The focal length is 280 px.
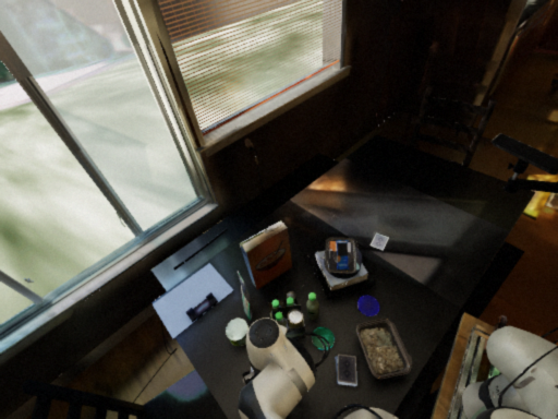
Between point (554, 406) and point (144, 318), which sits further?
point (144, 318)

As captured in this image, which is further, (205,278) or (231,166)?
(231,166)

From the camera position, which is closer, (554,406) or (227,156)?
(554,406)

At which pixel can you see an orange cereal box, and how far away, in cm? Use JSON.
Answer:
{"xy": [271, 251], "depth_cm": 113.8}

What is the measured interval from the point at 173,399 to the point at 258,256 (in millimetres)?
773

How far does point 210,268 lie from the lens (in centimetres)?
134.3

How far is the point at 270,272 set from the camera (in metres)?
1.225

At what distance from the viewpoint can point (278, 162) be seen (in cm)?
224.8

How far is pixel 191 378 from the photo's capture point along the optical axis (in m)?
1.296

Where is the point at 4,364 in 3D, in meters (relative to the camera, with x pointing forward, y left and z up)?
(1.415, 1.383, -0.784)

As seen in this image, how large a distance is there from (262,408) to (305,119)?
2052 millimetres

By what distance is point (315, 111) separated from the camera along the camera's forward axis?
7.538 feet

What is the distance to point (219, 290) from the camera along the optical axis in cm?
125.6

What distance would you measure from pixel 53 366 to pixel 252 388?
67.54 inches

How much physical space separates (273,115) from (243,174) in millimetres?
459

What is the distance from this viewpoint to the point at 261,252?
1.098 m

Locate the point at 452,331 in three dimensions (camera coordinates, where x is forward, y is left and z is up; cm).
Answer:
(132.6, -82.2, -57.4)

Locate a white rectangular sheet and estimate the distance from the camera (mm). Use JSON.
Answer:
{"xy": [196, 287], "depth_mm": 1280}

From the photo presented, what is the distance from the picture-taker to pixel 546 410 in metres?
0.451
